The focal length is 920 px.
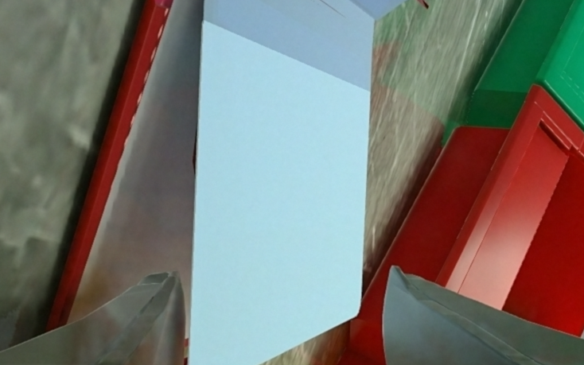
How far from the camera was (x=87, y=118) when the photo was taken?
4.85 inches

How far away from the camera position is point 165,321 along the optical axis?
0.11 m

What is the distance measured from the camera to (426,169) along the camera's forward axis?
1.214 feet

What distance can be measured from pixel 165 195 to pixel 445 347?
0.06 m

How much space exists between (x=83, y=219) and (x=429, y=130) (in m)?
0.23

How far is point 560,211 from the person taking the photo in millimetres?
387

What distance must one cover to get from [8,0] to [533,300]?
15.01 inches

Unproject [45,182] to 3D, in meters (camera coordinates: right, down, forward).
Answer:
(-0.032, 0.000, 0.119)

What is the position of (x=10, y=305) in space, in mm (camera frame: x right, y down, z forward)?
(-38, 17, 122)

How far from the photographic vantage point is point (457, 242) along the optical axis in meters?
0.31

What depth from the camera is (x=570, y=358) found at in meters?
0.09

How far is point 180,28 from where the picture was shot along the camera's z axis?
0.13 m

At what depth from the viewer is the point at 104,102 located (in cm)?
12.6

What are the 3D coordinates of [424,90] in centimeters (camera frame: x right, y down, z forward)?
(4.4, -3.1, 31.2)

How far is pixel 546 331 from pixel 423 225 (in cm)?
24.9

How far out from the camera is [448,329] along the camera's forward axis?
105 mm
